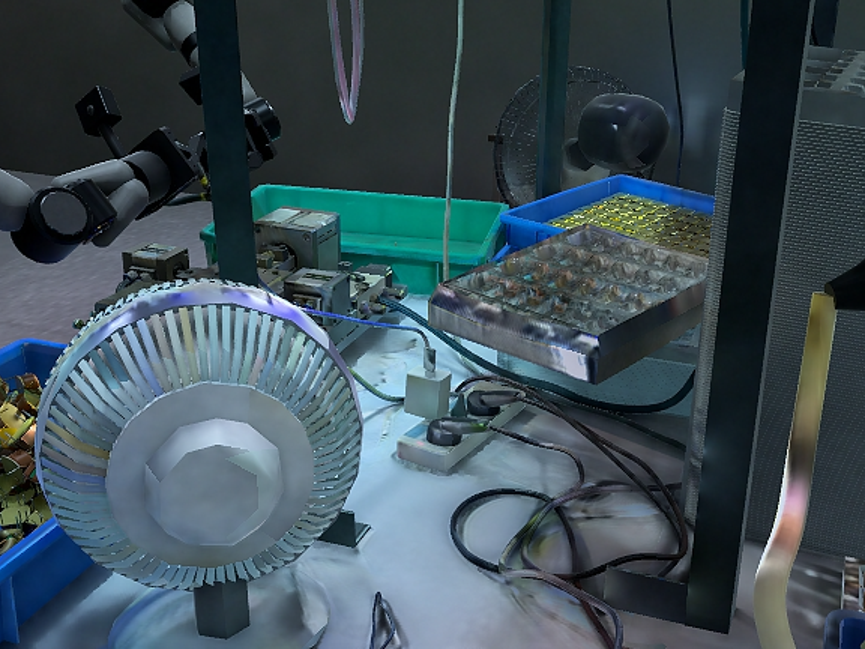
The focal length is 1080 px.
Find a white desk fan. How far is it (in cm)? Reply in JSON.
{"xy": [186, 404], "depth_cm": 76.8}
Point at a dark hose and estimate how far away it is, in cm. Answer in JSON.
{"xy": [539, 383], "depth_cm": 130.6}
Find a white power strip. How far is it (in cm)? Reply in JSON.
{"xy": [415, 437], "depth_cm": 116.1}
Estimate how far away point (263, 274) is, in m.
1.39
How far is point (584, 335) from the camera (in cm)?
115.0
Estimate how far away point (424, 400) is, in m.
1.20
